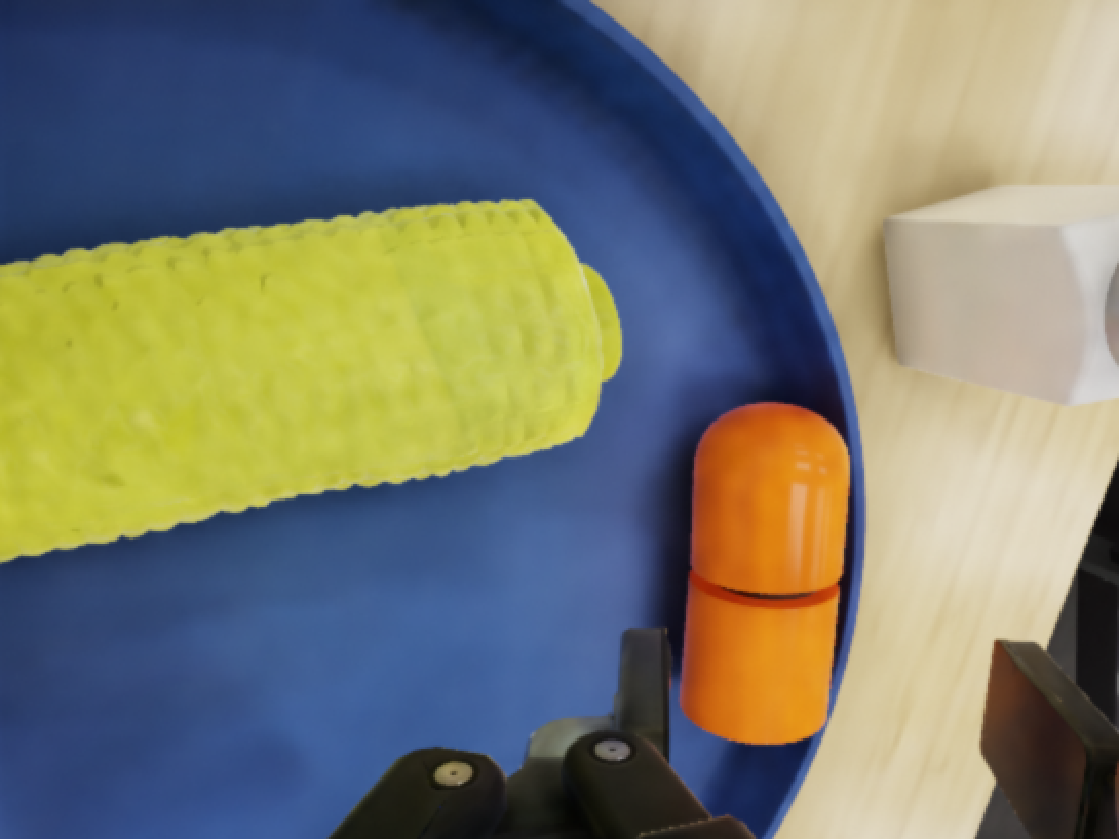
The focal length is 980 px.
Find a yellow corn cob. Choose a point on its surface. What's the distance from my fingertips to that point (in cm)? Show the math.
Where the fingertips would meet: at (821, 673), depth: about 16.8 cm
Yellow corn cob: at (128, 351), depth: about 12.9 cm
Forward = object depth - fingertip depth = 12.9 - 16.8 = -3.9 cm
Right of the fingertips: about -9.8 cm
Down from the fingertips: about -5.0 cm
Distance = sqrt(forward^2 + right^2 + down^2) = sqrt((-3.9)^2 + (-9.8)^2 + (-5.0)^2) = 11.7 cm
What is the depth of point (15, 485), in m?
0.128
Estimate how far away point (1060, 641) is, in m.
1.502
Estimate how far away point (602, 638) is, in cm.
21.6
